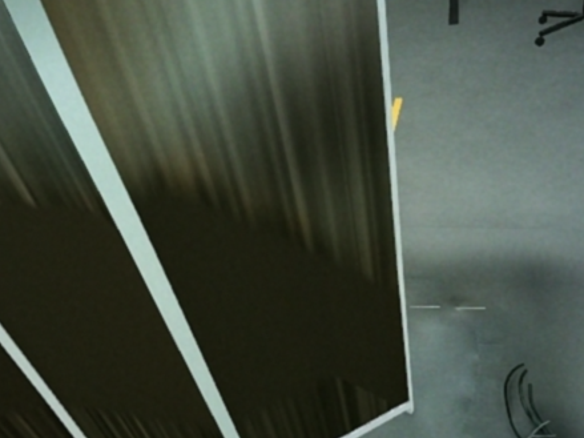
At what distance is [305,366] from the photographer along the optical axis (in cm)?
132.9

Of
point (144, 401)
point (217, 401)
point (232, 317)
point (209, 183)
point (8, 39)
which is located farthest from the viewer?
point (144, 401)

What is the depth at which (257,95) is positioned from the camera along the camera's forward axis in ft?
2.930

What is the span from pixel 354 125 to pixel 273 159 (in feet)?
0.558

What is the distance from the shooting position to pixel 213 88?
2.797 ft

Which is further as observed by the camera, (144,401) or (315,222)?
(144,401)

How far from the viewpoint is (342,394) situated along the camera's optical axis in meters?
1.461

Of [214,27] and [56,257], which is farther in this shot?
[56,257]

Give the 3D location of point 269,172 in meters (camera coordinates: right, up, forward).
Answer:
(-0.041, 0.084, 0.983)

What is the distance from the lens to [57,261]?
1042mm

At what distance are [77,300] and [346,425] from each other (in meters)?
0.848

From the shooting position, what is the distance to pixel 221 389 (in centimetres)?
122.7

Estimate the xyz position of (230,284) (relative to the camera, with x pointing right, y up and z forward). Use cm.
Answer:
(-12.1, -12.9, 108.3)

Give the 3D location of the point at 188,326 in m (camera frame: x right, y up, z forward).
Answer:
(-0.204, -0.212, 1.075)

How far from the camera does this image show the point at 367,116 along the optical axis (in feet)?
3.351

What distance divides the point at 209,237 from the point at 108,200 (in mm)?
205

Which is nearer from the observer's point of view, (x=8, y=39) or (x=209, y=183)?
(x=8, y=39)

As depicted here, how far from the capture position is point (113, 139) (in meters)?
0.815

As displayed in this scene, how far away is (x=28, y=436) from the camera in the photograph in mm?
1536

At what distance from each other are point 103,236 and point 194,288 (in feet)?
0.658

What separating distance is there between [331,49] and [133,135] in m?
0.355

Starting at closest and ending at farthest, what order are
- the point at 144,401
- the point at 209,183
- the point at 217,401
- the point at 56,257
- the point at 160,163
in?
the point at 160,163, the point at 209,183, the point at 56,257, the point at 217,401, the point at 144,401

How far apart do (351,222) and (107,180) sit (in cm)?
51.3
